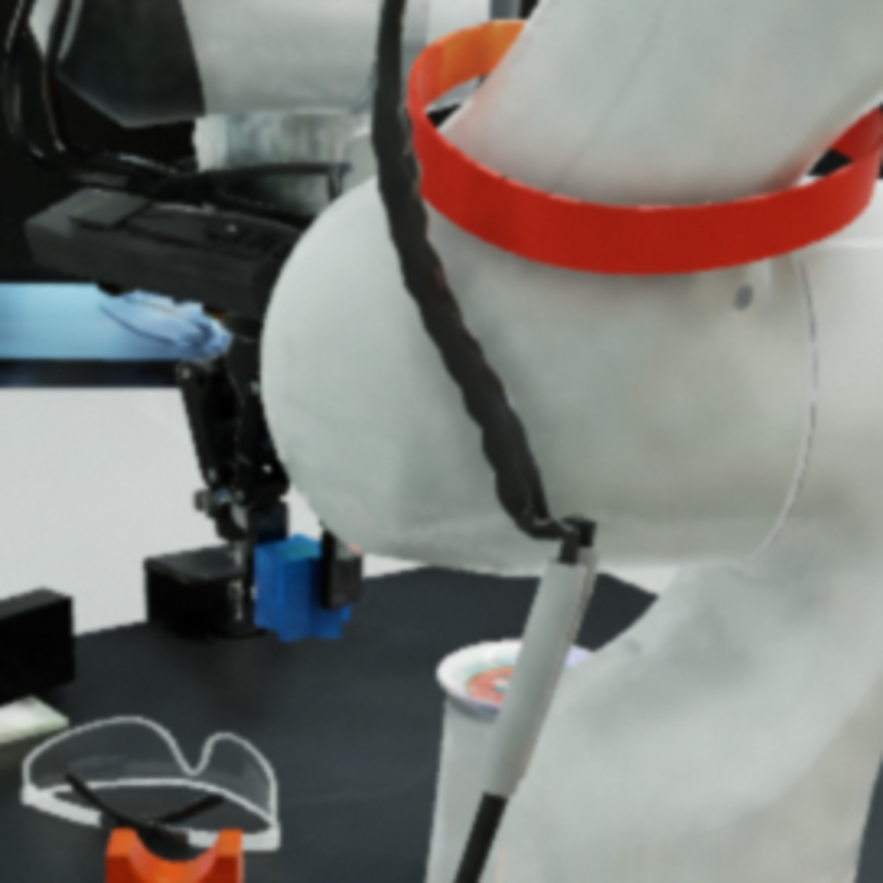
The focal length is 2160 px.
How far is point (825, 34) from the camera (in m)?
0.508
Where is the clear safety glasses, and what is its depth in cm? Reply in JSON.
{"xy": [226, 760], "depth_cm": 114.1}
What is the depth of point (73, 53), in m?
0.769
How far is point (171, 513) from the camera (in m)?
2.547
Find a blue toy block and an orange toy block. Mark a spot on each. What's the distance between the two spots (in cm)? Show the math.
Blue toy block: pixel (278, 610), depth ≈ 99.7 cm
Orange toy block: pixel (216, 874), depth ≈ 102.4 cm
Gap across the image ≈ 12.9 cm
Depth gap = 102.4 − 99.7 = 2.7 cm
Total distance = √(gap across the image² + depth gap²) = √(12.9² + 2.7²) = 13.2 cm
